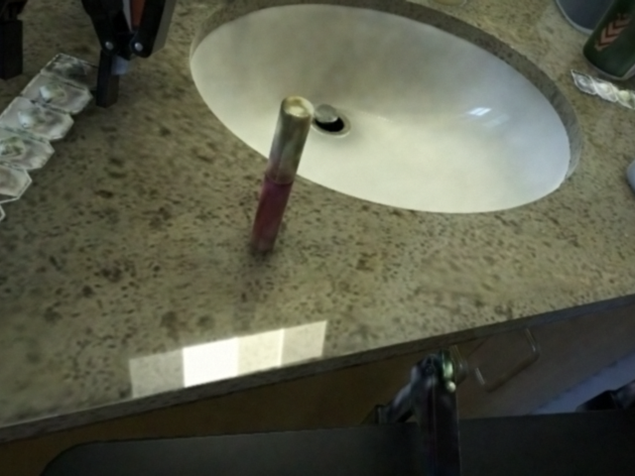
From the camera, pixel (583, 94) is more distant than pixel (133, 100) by 19.6 centimetres.
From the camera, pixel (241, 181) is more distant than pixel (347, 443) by 9.2 centimetres.
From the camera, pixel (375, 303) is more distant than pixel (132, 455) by 8.2 centimetres.
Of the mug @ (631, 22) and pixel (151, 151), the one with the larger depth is the mug @ (631, 22).
